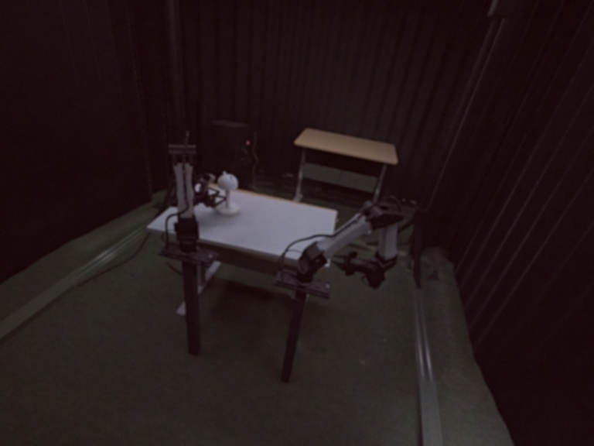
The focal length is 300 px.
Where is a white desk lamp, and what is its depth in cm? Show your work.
Position in the image: (225, 180)
Edges: (225, 216), (232, 175)
Apparent size = √((232 − 225)² + (216 − 175)²) = 42 px
Real size ≈ 20.6 cm
Distance from the camera = focal length × real size / apparent size = 300 × 20.6 / 42 = 147.1 cm
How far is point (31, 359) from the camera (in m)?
1.354
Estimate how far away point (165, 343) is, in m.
1.510
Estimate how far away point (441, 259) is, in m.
2.482
